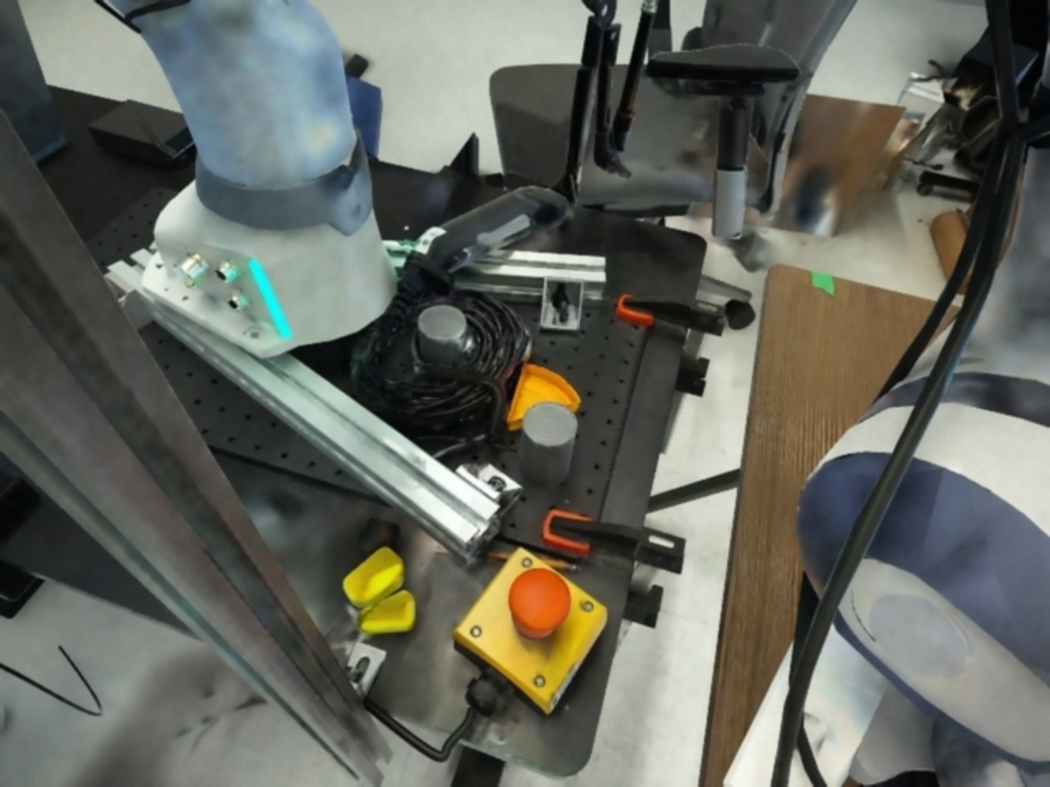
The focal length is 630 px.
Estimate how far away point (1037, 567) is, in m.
0.16
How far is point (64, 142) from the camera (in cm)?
82.4
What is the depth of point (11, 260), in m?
0.13
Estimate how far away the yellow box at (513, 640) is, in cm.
39.8
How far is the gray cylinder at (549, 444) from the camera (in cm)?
49.4
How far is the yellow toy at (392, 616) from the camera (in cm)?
42.7
